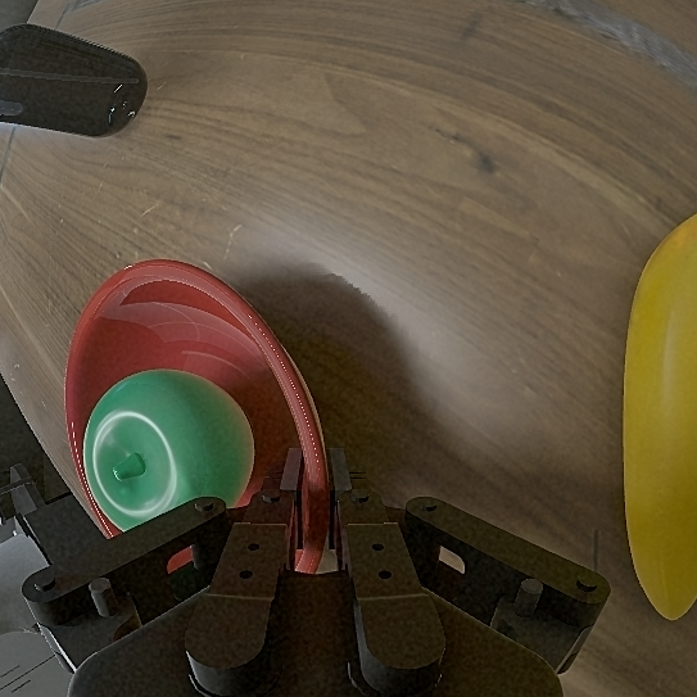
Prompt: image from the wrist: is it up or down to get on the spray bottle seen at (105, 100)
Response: up

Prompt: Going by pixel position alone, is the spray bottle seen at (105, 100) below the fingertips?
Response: no

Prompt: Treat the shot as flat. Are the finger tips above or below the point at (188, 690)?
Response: above

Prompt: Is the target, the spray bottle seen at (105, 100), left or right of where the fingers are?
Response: left

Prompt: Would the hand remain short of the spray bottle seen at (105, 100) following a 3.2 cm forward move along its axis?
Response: yes

